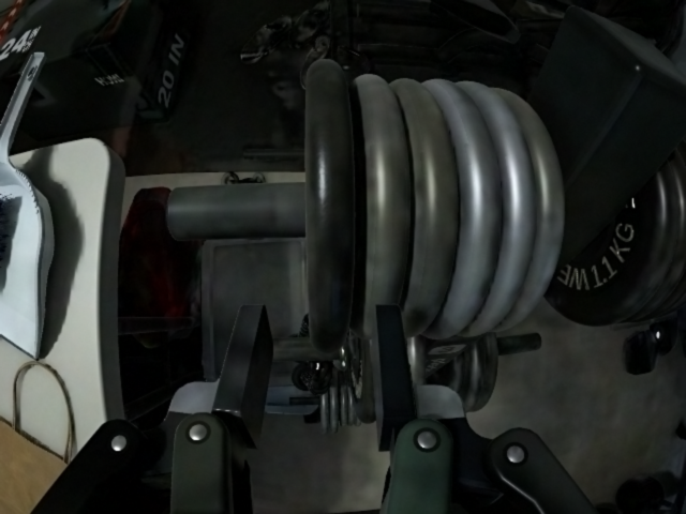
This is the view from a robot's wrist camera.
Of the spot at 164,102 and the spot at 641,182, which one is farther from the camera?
the spot at 164,102
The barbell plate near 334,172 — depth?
0.097 metres
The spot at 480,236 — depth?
0.108 metres
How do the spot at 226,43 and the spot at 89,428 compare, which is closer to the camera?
the spot at 89,428
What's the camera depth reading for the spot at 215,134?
1.230 metres
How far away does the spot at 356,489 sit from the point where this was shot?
1.084 metres
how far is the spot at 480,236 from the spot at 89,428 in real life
0.400 metres
